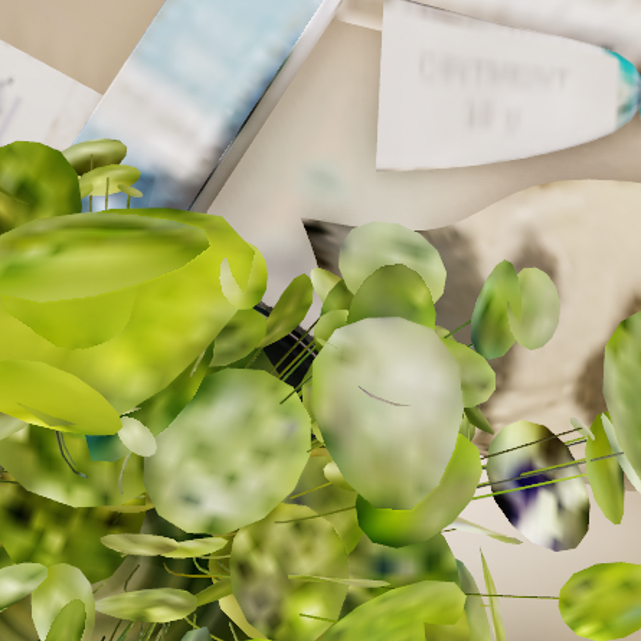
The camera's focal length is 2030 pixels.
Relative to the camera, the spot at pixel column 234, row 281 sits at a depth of 41 centimeters.
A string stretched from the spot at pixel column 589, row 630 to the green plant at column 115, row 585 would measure 15 centimeters.
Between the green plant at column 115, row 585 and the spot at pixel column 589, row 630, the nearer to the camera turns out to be the spot at pixel column 589, row 630.
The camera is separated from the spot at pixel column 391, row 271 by 46 centimeters.
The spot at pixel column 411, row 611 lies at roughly 48 centimeters from the camera.
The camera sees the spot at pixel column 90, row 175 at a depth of 54 centimeters.
